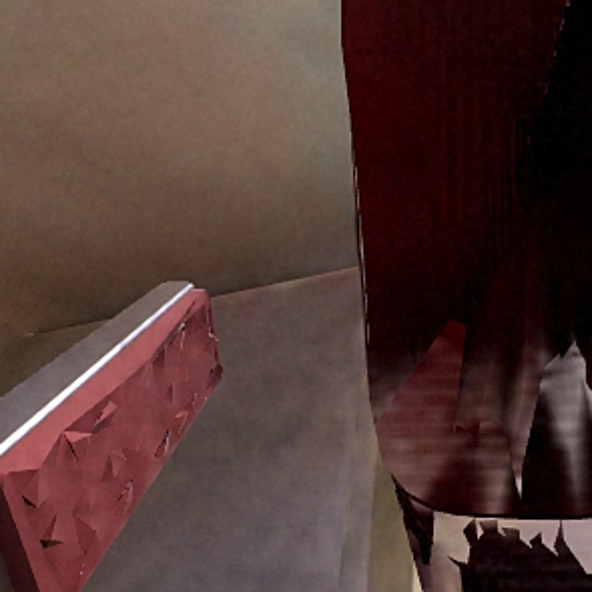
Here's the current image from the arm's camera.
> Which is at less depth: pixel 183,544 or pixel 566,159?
pixel 566,159
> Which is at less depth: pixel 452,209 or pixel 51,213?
pixel 452,209
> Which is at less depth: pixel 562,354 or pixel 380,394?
pixel 380,394
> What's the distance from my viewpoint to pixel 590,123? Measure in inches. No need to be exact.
about 5 inches
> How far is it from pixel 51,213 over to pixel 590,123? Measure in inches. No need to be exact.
about 24 inches
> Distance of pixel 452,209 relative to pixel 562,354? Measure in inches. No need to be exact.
about 3 inches
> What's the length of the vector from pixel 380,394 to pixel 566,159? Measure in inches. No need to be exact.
about 5 inches
